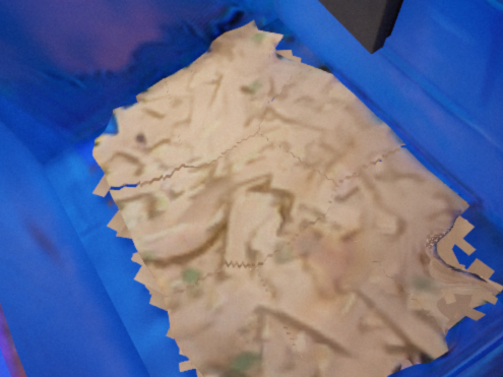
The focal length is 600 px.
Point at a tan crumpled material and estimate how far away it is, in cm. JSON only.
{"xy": [278, 186], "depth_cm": 14.9}
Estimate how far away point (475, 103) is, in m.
0.120
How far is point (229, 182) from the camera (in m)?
0.154
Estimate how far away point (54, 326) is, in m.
0.105
